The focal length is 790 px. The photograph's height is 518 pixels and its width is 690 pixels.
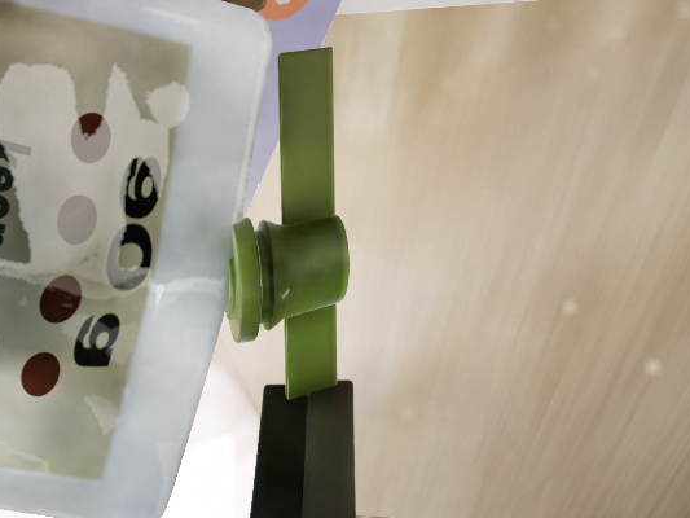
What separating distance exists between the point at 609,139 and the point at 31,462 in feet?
5.22

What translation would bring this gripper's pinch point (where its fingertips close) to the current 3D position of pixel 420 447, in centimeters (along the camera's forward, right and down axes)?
(183.1, 19.3, 43.9)

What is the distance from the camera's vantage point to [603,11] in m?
1.34

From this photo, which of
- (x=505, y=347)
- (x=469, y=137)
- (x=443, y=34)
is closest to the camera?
(x=443, y=34)

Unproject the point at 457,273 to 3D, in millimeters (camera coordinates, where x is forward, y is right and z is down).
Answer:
(1594, 227, 30)

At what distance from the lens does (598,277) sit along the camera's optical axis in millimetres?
1894

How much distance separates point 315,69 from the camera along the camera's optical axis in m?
0.12

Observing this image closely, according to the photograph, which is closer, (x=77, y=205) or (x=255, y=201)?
(x=77, y=205)

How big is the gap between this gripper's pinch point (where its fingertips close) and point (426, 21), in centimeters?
110.7

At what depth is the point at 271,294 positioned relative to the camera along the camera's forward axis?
11.2cm

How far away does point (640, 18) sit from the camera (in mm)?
1403

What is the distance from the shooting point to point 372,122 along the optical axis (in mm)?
1232

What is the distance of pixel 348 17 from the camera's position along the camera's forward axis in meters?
1.09

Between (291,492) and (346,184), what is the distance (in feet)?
3.90

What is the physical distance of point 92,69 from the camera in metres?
0.11

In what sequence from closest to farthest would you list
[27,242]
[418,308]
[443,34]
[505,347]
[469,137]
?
[27,242] → [443,34] → [469,137] → [418,308] → [505,347]

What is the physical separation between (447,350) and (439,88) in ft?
2.25

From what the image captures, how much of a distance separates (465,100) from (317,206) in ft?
4.04

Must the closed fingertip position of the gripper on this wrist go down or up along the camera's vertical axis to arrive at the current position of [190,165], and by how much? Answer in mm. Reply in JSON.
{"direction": "up", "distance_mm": 42}

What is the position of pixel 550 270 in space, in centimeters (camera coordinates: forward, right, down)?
(176.4, 45.7, 2.4)

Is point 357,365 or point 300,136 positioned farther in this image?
point 357,365

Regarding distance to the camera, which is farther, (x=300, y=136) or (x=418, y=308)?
(x=418, y=308)

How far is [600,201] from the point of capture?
1695mm

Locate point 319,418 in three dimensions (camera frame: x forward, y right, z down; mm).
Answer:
(119, -4, 24)

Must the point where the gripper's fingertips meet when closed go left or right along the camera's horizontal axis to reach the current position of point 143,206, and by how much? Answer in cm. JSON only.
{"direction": "left", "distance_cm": 2.2}

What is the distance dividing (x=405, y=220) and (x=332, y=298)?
1.30 meters

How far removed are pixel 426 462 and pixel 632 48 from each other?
1.12 m
